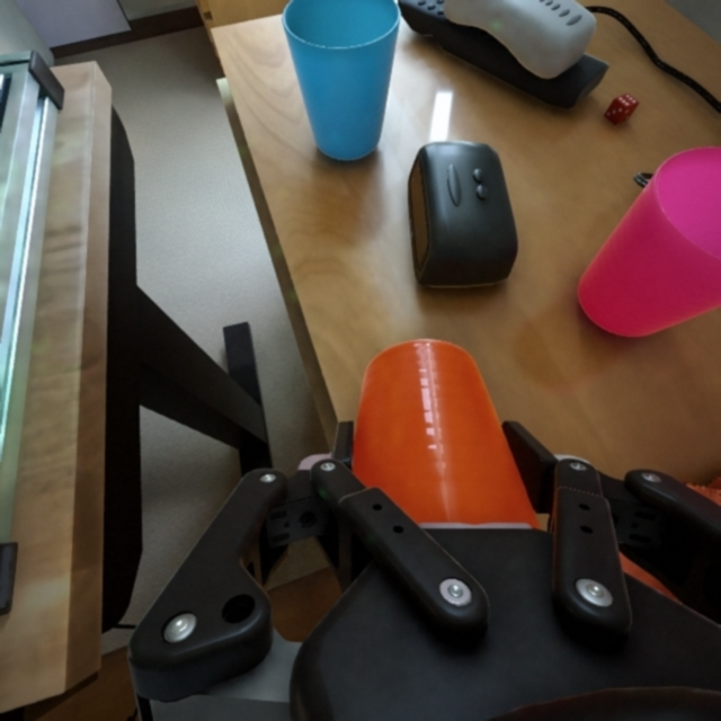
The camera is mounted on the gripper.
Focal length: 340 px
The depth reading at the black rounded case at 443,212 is 0.22 metres.
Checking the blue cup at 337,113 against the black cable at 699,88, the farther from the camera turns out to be the black cable.
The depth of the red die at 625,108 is 0.29 metres.
